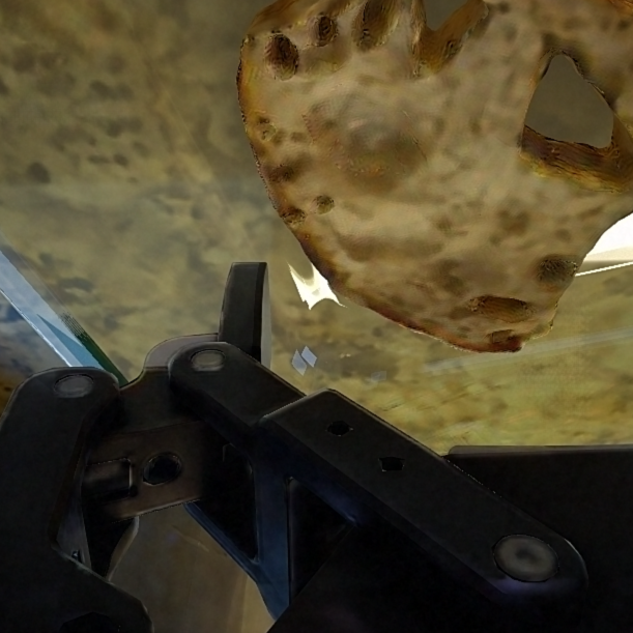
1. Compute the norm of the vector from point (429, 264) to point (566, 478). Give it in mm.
Roughly 86 millimetres.
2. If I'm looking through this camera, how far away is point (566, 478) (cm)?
Roughly 9.2 centimetres from the viewpoint.
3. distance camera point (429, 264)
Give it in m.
Somewhere near 0.172 metres.
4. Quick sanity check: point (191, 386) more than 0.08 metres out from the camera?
yes
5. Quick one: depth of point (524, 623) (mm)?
Somewhere near 67 millimetres.
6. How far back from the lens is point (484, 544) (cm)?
Estimated at 7.3 centimetres.
